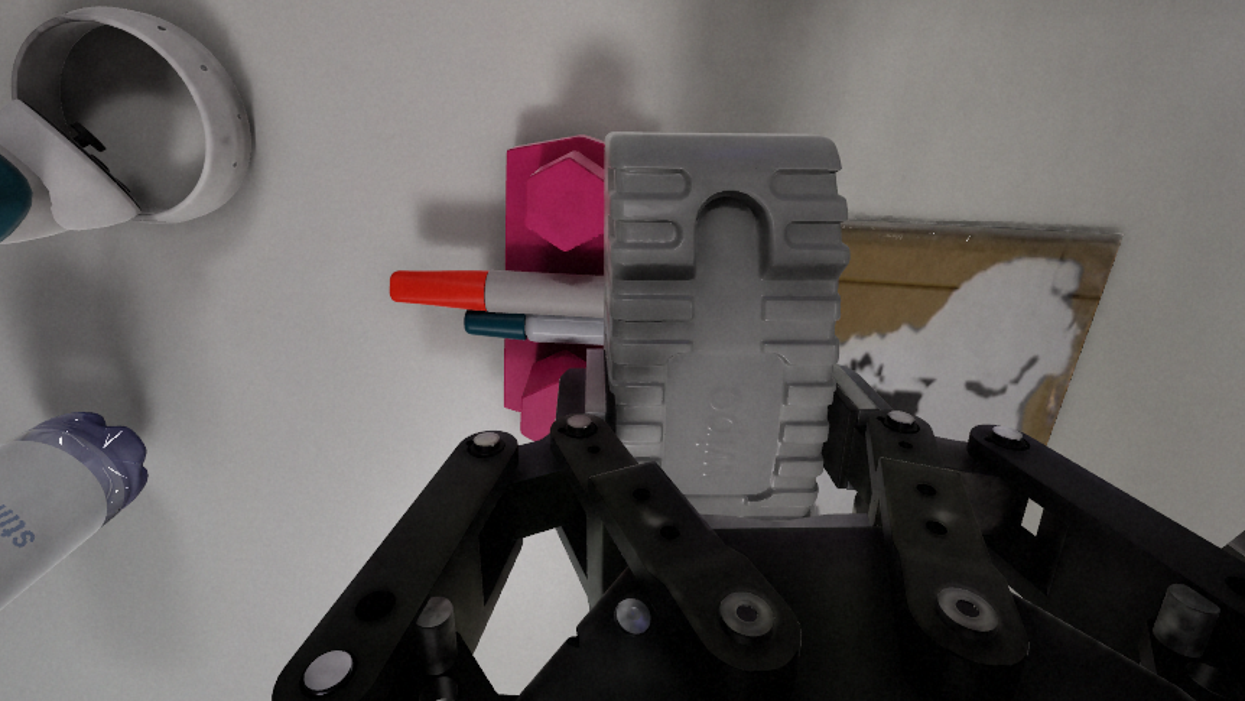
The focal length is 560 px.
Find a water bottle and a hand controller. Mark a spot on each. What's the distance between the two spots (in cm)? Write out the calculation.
Water bottle: pixel (16, 513), depth ≈ 24.8 cm
Hand controller: pixel (20, 198), depth ≈ 20.4 cm
Offset across the image ≈ 14.0 cm
Depth offset = 24.8 - 20.4 = 4.4 cm
Total distance = √(offset across the image² + depth offset²) = √(14.0² + 4.4²) = 14.7 cm
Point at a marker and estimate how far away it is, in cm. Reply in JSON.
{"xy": [572, 331], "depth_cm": 25.5}
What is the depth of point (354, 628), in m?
0.07
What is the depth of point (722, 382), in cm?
13.6
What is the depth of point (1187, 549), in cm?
8.5
